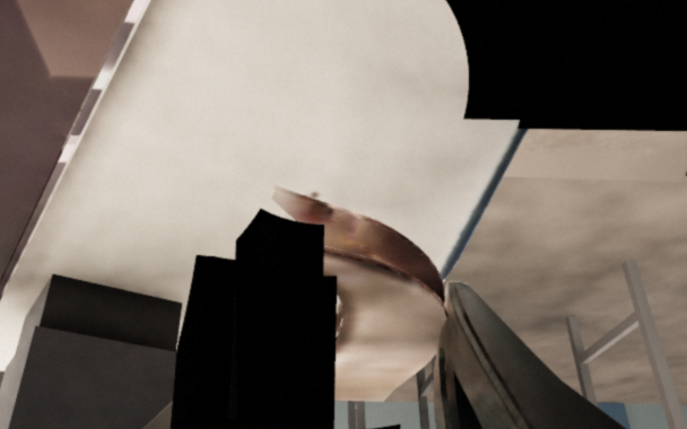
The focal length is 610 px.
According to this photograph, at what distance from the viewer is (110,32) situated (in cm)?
8.1

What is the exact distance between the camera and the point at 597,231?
5.613 ft

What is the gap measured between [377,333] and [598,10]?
0.102m

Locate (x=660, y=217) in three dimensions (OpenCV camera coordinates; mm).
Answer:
(844, 8, 1648)

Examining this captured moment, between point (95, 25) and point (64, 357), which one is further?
point (64, 357)

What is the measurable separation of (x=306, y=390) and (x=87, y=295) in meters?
0.166

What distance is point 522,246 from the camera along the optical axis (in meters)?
1.777

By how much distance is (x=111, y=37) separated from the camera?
3.24 inches

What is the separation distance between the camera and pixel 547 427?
0.236 ft

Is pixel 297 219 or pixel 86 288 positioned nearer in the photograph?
pixel 297 219

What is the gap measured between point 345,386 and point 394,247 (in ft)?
0.217

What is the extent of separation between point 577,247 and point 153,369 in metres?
1.781

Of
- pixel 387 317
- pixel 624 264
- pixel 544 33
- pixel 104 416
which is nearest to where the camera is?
pixel 544 33

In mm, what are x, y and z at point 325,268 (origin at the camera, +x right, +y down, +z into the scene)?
(-3, 8, 88)

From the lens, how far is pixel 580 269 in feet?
6.274

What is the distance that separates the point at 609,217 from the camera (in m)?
1.643

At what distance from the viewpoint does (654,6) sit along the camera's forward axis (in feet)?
0.054

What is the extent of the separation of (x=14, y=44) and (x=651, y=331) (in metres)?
1.931

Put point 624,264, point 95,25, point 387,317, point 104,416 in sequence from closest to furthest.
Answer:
1. point 95,25
2. point 387,317
3. point 104,416
4. point 624,264

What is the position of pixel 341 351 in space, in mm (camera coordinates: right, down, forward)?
(0, 28, 125)

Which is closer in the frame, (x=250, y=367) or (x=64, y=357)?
(x=250, y=367)

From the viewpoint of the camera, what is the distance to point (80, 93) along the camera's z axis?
91 mm
